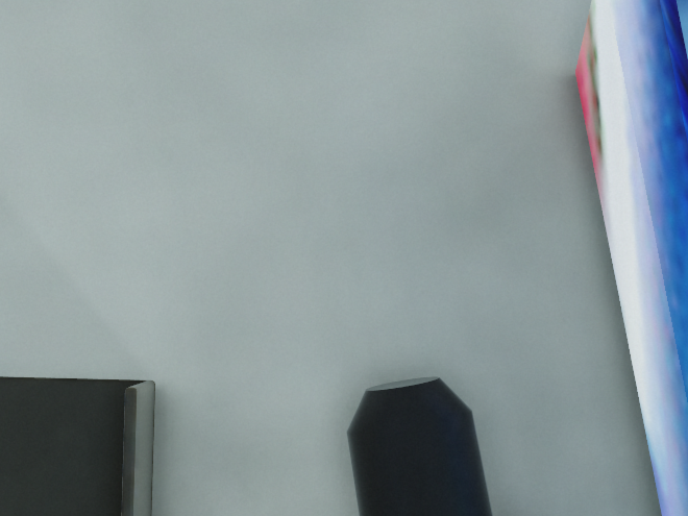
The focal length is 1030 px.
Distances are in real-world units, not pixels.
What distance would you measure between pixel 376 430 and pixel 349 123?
0.294ft

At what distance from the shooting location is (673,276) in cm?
24.0

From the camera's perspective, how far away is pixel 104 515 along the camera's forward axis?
0.928ft

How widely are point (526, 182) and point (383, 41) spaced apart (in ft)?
0.19

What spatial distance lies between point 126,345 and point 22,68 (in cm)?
8.4

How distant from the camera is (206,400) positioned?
0.29 meters

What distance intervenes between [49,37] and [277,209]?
0.08 meters

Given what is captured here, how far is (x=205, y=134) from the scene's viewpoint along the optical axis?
294 millimetres

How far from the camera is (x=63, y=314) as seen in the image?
28.7cm

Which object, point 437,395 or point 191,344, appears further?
point 191,344

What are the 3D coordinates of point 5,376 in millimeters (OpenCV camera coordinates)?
(-95, 33, 285)

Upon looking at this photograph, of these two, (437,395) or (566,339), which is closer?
(437,395)

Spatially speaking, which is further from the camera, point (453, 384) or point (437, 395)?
point (453, 384)

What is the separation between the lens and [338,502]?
0.29 metres

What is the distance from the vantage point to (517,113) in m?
0.30

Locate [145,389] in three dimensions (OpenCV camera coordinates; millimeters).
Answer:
(-52, 34, 266)

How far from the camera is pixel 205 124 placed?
29.4 centimetres

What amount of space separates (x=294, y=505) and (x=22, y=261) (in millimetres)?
103

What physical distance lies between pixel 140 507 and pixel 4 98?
0.12 meters

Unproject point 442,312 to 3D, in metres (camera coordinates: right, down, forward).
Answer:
(0.028, 0.015, 0.294)

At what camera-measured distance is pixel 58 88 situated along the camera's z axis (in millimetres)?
292
